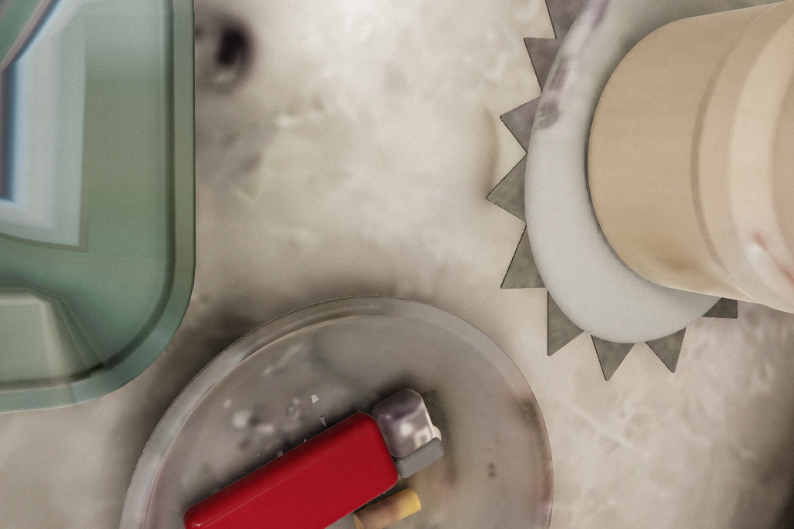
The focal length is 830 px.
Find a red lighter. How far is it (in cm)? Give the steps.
Pixel: (356, 457)
Edges: (293, 448), (335, 521)
Size in pixels = sqrt((335 - 293)**2 + (521 - 448)**2) = 84 px
Physical size ~ 2.5 cm
Distance = focal length * physical size / size in pixels = 830 * 2.5 / 84 = 24.7 cm
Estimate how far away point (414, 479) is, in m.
0.263
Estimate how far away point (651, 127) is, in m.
0.240
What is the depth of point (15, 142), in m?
0.145
